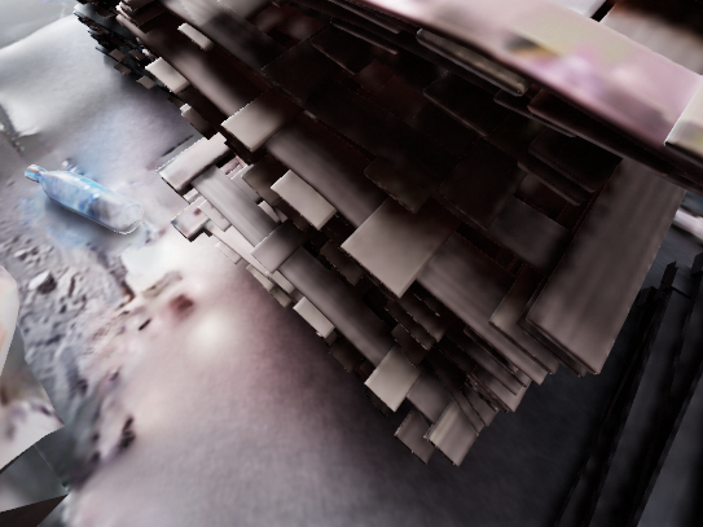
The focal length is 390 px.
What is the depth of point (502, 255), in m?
0.300
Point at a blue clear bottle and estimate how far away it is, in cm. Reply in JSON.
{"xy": [109, 201], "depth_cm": 47.9}
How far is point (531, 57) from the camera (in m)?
0.092
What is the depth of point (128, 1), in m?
0.234
